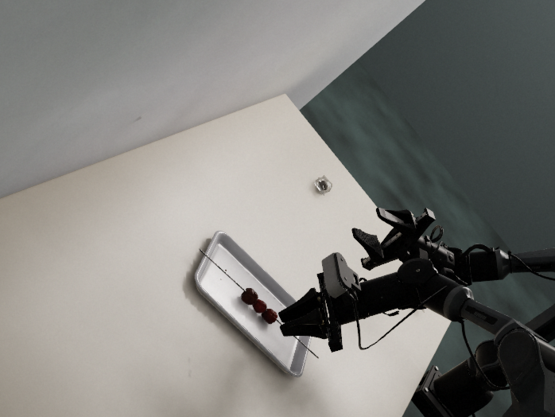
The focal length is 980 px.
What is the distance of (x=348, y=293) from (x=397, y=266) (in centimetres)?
75.8

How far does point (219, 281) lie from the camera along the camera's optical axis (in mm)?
1659

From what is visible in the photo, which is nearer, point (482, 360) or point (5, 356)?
point (5, 356)

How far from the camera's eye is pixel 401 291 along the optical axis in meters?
1.546

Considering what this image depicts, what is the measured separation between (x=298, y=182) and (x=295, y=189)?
0.035m

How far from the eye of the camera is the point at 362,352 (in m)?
1.885

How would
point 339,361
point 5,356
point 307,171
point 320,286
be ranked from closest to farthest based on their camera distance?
1. point 5,356
2. point 320,286
3. point 339,361
4. point 307,171

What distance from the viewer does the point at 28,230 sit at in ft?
4.528

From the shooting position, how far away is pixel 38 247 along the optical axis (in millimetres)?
1374

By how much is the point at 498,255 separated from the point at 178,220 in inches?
23.38

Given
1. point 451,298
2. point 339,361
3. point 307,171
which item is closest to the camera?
point 451,298

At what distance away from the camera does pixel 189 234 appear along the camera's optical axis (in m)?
1.684

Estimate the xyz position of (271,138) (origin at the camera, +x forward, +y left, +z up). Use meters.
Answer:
(2.167, 0.013, 0.153)

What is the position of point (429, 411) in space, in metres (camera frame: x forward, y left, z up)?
(1.950, -0.305, -0.406)

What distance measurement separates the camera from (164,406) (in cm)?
136.5

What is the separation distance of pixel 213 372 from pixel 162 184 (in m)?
0.382

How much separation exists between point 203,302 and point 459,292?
0.412m

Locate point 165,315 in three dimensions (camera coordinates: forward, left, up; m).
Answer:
(1.495, 0.171, -0.163)

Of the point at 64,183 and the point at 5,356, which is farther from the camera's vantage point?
the point at 64,183

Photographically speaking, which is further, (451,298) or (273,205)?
(273,205)

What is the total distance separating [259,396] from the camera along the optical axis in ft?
5.073

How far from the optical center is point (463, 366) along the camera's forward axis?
1.933 meters

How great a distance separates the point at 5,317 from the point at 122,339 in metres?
0.194
